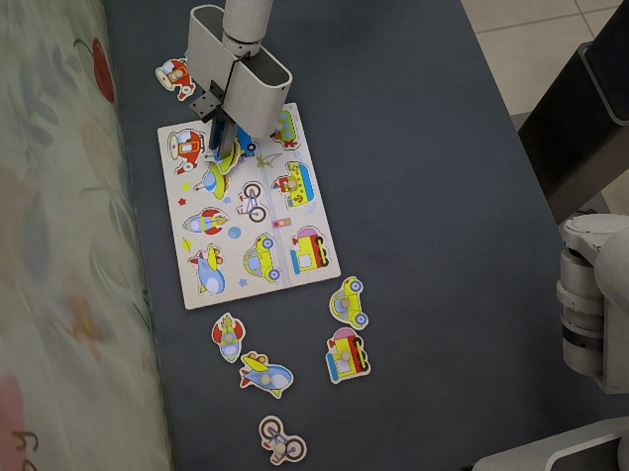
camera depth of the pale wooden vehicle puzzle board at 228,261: 77.3 cm
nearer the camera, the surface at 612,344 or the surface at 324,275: The surface at 612,344
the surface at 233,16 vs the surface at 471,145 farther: The surface at 471,145
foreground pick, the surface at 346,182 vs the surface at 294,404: The surface at 294,404
